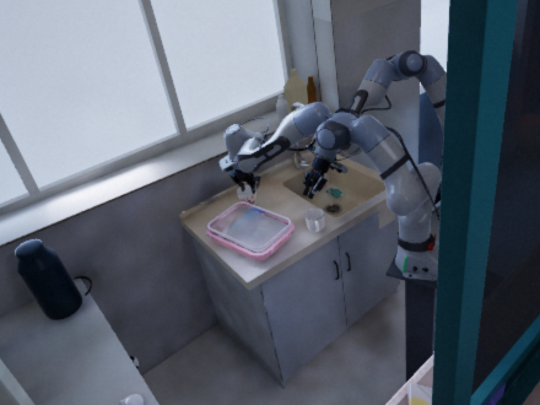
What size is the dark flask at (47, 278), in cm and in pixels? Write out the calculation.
Physical size: about 31.7 cm
Endpoints: (24, 242), (70, 315)
Size in the image = sqrt((70 - 24)^2 + (315 - 242)^2) = 86 px
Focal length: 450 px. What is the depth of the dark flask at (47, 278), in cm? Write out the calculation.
Distance = focal length * physical size / size in the image = 450 * 31.7 / 86 = 165.9 cm
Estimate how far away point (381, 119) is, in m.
2.622
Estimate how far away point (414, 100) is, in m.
2.778
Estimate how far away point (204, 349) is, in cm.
239.4
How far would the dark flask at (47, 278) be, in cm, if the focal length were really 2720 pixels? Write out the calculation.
Distance = focal length * physical size / size in the image = 2720 * 31.7 / 86 = 1002.6 cm
